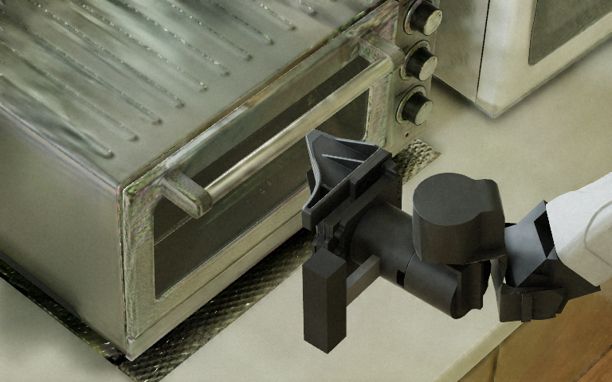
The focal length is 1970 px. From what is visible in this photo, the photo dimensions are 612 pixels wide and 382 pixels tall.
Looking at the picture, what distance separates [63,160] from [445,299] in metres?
0.360

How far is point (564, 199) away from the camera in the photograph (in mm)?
1583

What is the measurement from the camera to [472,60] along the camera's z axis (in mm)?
2042

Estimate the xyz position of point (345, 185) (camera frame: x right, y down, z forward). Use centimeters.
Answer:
(3.3, -0.4, 162.3)

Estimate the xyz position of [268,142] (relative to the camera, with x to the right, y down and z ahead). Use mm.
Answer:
(-33, -43, 1714)

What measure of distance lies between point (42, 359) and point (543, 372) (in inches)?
21.61

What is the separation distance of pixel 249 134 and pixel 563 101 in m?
0.495

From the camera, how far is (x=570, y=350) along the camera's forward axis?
2.105 m

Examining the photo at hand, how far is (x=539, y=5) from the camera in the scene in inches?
78.03

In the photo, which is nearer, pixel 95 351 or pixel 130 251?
pixel 130 251

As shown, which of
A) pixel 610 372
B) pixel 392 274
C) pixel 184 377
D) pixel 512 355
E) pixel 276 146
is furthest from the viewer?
pixel 610 372

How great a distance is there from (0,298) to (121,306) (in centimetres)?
18.4

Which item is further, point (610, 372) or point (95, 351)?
point (610, 372)

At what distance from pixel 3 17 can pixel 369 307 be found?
0.447m

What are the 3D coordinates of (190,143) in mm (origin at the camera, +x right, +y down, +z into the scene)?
(-100, -41, 1693)

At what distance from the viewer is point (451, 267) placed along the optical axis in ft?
5.124

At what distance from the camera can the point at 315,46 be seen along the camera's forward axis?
1.786 metres

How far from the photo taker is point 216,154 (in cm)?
172.2

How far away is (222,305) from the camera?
6.233 feet

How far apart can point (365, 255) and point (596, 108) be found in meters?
0.574

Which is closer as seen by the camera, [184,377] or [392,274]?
[392,274]

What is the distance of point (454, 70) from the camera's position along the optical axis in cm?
207.3

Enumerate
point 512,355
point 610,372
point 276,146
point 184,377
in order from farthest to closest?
point 610,372 → point 512,355 → point 184,377 → point 276,146
